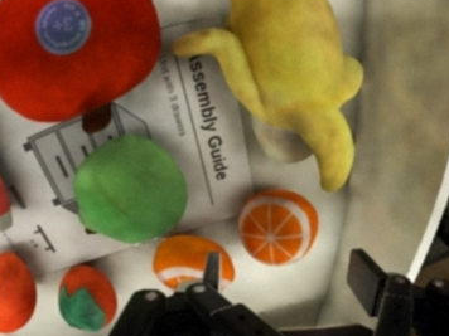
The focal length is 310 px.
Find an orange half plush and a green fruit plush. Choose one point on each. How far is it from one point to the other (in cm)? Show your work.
Orange half plush: pixel (275, 230), depth ≈ 20.1 cm
Green fruit plush: pixel (136, 184), depth ≈ 15.0 cm
Gap across the image ≈ 8.3 cm
Depth gap = 20.1 − 15.0 = 5.1 cm
Distance = √(gap across the image² + depth gap²) = √(8.3² + 5.1²) = 9.7 cm
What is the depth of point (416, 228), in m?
0.175
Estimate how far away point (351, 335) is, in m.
0.089
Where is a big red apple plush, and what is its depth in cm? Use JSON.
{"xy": [61, 10], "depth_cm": 8.6}
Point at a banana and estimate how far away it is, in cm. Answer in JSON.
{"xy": [283, 63], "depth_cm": 12.6}
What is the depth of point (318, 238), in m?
0.279
